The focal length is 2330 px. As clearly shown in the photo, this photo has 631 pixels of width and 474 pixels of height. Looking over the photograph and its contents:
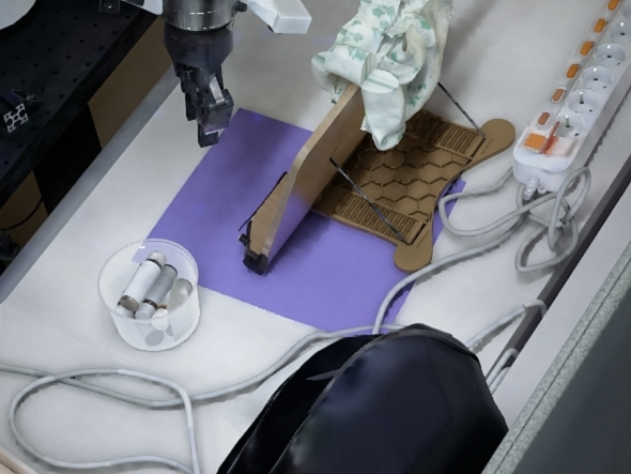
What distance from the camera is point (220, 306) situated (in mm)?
2706

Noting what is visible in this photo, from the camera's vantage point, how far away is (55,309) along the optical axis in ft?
8.967

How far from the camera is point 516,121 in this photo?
9.263 ft

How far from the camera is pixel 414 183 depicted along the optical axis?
277.6cm

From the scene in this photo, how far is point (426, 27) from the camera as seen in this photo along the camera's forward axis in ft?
8.507

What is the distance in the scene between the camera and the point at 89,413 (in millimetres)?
2636

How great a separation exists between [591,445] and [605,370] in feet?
0.305

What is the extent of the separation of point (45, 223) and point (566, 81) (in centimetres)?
65.2

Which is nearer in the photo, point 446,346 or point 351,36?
point 446,346

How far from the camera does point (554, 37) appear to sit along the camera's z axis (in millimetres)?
2899

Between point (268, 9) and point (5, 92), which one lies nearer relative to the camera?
point (268, 9)

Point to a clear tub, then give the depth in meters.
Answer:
(108, 283), 2.681 meters

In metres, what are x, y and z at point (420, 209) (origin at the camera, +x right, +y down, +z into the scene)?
(0.124, -0.033, 2.750)

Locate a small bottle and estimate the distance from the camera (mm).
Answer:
(152, 266), 2671 mm

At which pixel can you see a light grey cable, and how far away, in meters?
(558, 197), 2.604 meters

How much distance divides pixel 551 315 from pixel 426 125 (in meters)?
0.320

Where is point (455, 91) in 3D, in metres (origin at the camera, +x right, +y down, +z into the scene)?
(0.172, -0.179, 2.865)

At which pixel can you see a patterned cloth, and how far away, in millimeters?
(385, 19), 2571 millimeters

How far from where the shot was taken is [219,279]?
2729mm

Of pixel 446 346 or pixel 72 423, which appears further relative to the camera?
pixel 72 423

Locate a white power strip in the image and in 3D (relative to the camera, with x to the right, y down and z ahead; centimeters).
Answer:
[567, 122], at (29.9, -13.6, 276.5)

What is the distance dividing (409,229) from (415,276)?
83mm
